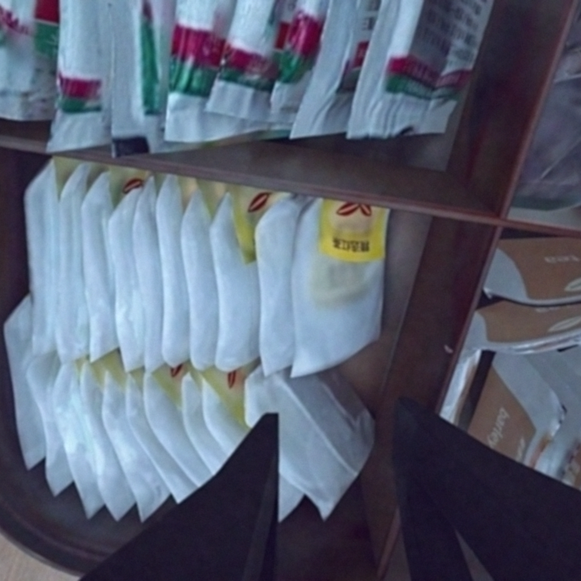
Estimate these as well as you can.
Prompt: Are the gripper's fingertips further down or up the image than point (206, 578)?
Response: up

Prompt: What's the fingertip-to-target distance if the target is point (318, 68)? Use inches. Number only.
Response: 2.9

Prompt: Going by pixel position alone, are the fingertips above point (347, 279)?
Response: no

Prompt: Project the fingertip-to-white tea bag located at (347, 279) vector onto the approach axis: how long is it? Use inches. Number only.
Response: 2.7

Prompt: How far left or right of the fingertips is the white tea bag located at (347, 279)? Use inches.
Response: 0.3 to the right

